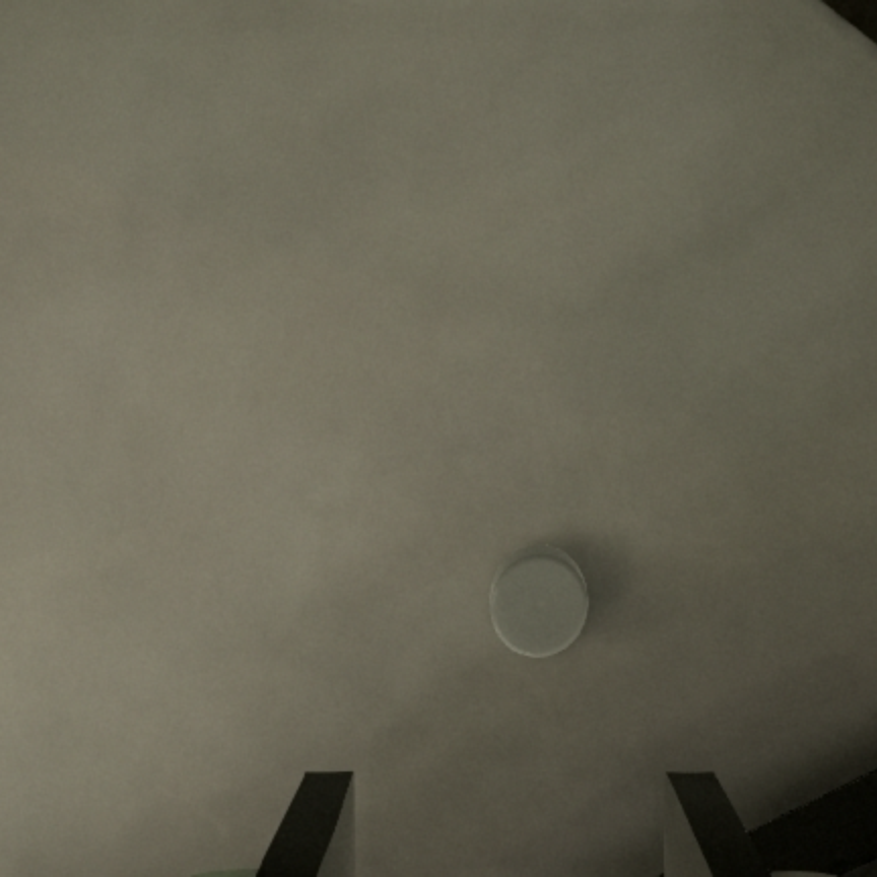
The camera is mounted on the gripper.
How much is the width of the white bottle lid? I'd estimate 0.026 meters.
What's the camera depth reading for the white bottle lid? It's 0.279 meters away.
